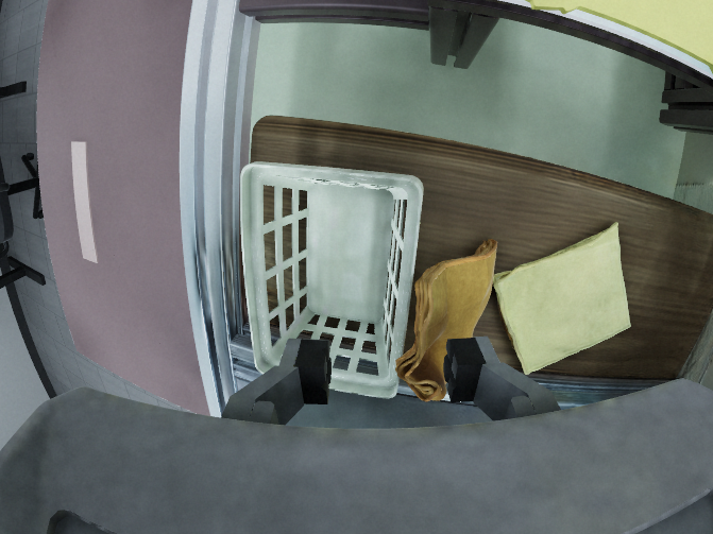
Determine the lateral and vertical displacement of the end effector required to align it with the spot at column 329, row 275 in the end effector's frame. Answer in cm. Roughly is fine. 4 centimetres left / 4 centimetres down.
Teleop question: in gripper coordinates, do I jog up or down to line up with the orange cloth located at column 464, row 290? Down.
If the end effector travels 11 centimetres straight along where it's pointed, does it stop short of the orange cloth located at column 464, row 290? Nope.
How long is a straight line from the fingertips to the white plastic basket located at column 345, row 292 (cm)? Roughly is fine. 15 centimetres.
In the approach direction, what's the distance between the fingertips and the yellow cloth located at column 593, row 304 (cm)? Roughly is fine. 10 centimetres.
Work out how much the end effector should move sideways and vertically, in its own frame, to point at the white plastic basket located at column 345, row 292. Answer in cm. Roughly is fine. 3 centimetres left / 5 centimetres down.
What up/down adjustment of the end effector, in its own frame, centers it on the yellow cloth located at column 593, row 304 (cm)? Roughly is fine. 5 centimetres down.
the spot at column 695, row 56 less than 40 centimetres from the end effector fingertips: Yep.
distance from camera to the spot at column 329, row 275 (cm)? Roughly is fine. 27 centimetres.
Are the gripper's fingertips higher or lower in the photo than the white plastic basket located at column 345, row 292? Lower.
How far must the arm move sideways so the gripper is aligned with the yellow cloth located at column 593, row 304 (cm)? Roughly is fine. 17 centimetres right.
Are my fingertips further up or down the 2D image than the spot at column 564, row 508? Up.
